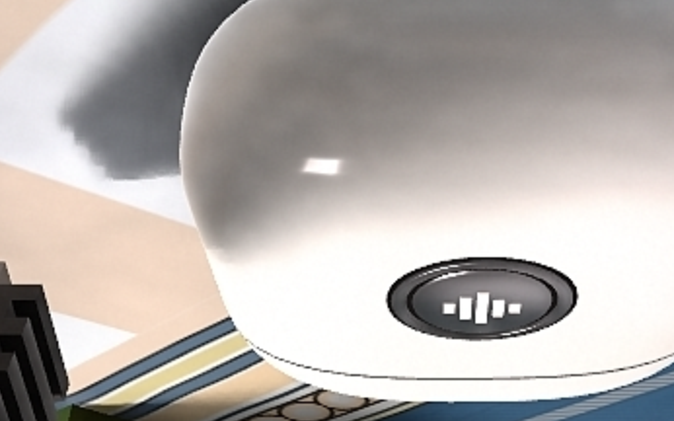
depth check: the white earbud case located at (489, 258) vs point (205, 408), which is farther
point (205, 408)
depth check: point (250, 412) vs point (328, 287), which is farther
point (250, 412)
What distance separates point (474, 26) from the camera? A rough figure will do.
about 7 centimetres
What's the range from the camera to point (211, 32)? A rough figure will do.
about 9 centimetres
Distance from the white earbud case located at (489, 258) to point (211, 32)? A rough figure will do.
about 3 centimetres
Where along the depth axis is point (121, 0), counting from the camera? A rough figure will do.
about 9 centimetres
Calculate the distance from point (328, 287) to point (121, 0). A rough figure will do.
about 3 centimetres
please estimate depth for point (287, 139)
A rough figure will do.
about 8 centimetres
